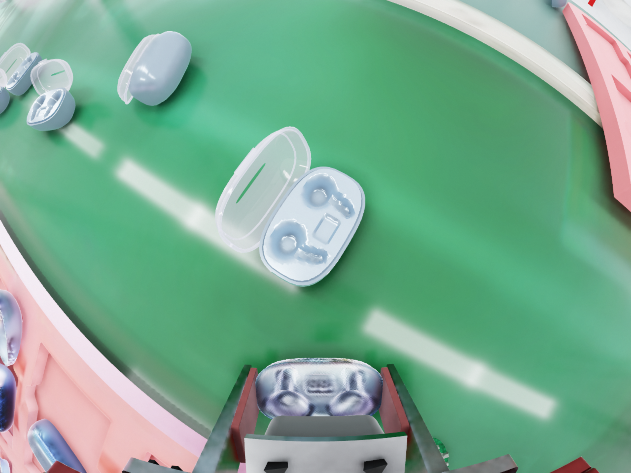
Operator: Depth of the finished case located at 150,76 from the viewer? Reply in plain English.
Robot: The finished case located at 150,76 lies at roughly 0.167 m from the camera.
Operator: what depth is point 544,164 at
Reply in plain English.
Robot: The camera is separated from point 544,164 by 0.180 m.
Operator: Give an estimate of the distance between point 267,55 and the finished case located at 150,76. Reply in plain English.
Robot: The direct distance between point 267,55 and the finished case located at 150,76 works out to 0.094 m.
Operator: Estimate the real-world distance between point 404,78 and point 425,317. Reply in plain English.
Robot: A string stretched from point 404,78 to point 425,317 would measure 0.171 m.
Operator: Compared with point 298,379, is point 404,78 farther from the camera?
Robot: Yes
